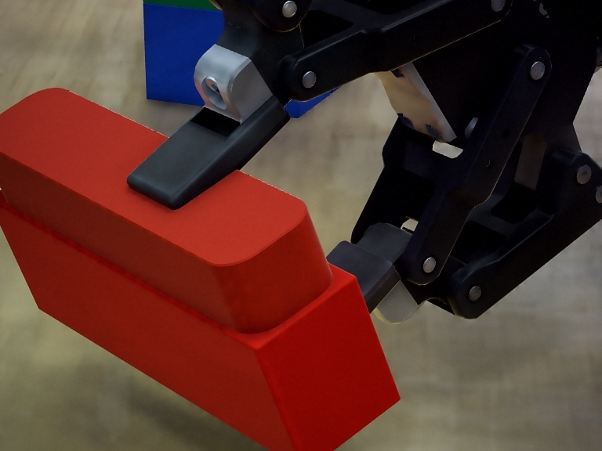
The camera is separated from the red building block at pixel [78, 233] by 616 mm.
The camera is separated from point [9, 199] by 645 mm.
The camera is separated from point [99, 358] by 699 mm.
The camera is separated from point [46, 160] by 618 mm.
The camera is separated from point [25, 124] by 637 mm.
